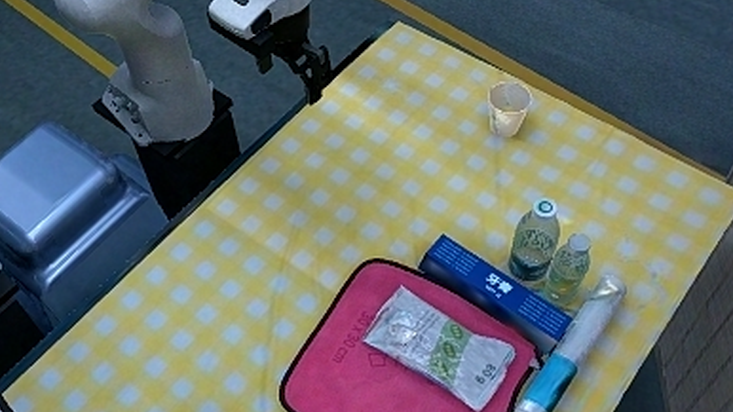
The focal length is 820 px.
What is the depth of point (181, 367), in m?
1.221
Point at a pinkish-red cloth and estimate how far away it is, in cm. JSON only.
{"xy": [403, 401], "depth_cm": 116.1}
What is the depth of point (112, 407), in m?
1.191
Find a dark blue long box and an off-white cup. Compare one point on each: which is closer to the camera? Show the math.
Dark blue long box: pixel (540, 323), depth ≈ 117.5 cm
Off-white cup: pixel (513, 93), depth ≈ 142.5 cm
Compare the depths: 117.5 < 142.5
Answer: dark blue long box
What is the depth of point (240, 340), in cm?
124.0
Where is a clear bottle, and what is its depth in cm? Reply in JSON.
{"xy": [528, 234], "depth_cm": 114.5}
